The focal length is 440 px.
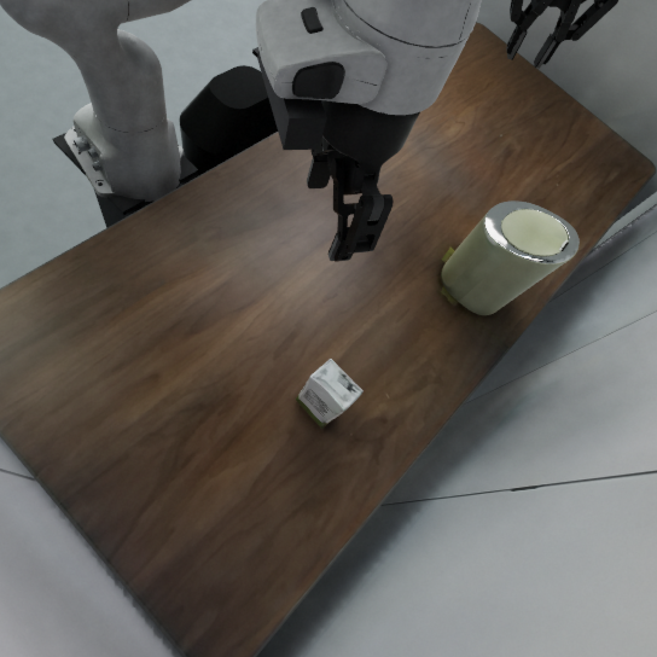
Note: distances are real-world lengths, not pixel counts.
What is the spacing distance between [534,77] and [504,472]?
3.350 feet

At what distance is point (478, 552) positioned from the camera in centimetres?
45.1

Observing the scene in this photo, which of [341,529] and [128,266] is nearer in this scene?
[341,529]

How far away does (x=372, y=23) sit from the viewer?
0.258 m

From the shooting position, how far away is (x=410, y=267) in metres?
0.798

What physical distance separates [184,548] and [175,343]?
0.276 meters

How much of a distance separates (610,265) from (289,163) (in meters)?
0.802

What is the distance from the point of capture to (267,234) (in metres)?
0.749

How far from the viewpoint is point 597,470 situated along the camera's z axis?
0.425m

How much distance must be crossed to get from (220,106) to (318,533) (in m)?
0.804

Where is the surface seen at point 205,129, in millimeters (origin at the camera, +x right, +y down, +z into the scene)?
(-257, -399, 896)

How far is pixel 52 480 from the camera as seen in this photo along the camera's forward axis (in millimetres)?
515

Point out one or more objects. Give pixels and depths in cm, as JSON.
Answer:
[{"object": "cream colored bin", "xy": [486, 277], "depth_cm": 72.2}]

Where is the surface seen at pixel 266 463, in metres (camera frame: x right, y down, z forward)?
(-0.091, 0.188, 0.591)

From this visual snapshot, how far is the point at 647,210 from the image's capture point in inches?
47.47

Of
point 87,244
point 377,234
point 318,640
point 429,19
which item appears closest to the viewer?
point 429,19

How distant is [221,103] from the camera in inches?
34.74

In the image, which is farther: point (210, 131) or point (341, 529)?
point (210, 131)
